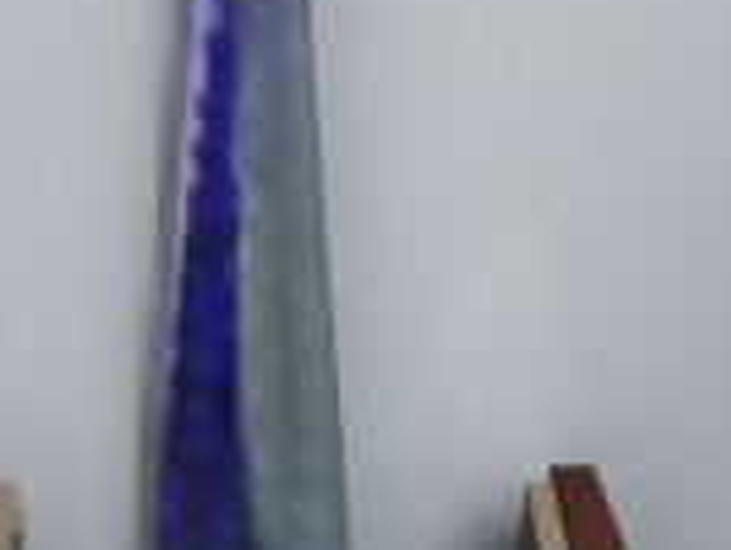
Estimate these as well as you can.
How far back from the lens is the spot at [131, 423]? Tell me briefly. 211 mm, roughly.
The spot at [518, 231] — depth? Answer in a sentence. The camera is 206 mm from the spot at [518, 231].
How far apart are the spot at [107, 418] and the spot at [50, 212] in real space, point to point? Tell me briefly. Best guess: 18 mm.
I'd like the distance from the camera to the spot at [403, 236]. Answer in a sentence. I'd estimate 206 mm.
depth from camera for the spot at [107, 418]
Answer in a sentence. I'd say 211 mm.
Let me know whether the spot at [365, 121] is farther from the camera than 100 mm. Yes.
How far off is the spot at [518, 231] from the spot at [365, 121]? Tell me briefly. Roughly 15 mm.
